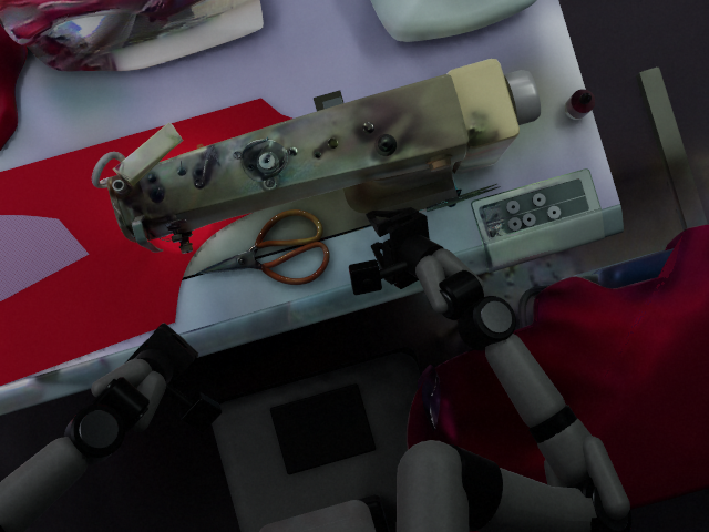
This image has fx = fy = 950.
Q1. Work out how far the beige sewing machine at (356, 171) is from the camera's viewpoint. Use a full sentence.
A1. Relative to the camera, the beige sewing machine at (356, 171) sits at a depth of 128 centimetres.

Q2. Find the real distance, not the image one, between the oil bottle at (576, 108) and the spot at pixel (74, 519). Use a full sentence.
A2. The actual distance between the oil bottle at (576, 108) and the spot at pixel (74, 519) is close to 153 centimetres.

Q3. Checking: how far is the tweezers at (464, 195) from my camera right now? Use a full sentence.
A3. The camera is separated from the tweezers at (464, 195) by 151 centimetres.

